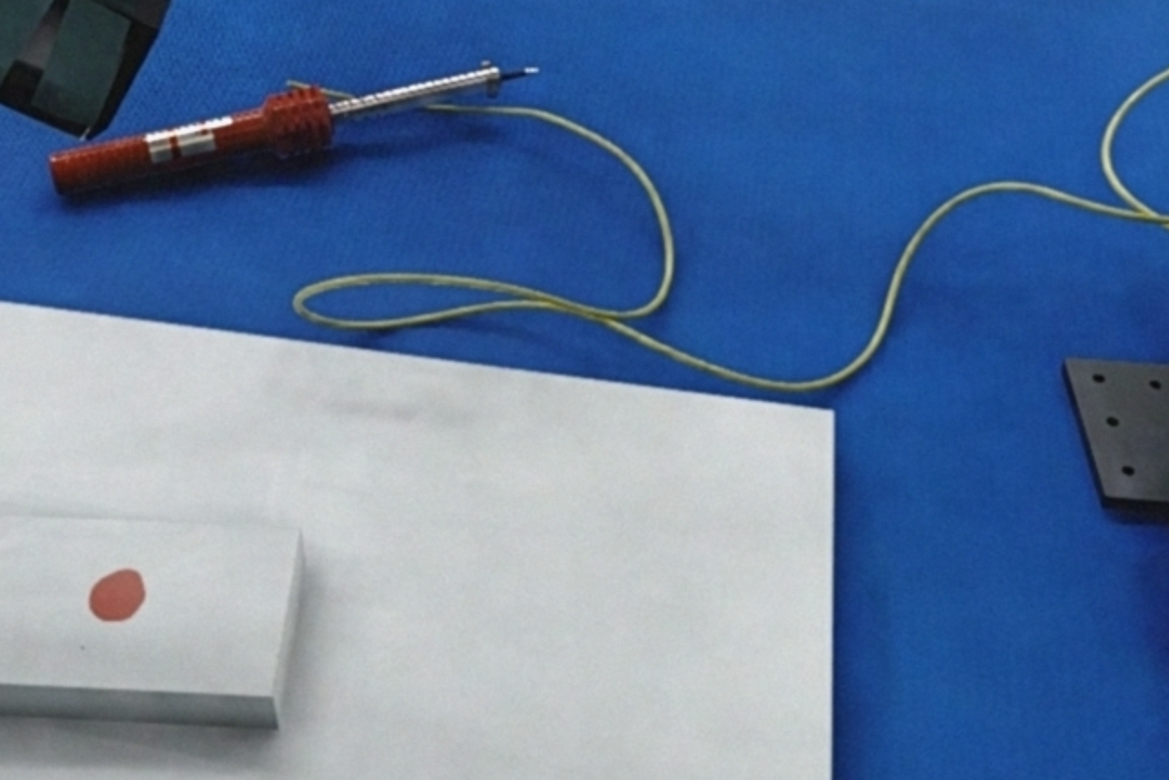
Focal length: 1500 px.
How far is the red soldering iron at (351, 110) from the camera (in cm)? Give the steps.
Real size ≈ 20.0 cm
Edge pixels: (51, 174), (537, 71)
Apparent size = sqrt((537 - 51)^2 + (174 - 71)^2) = 497 px
Depth = focal length * real size / apparent size = 1500 * 20.0 / 497 = 60.4 cm
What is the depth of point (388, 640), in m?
0.420
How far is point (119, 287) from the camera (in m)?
0.558
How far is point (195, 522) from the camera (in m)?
0.454
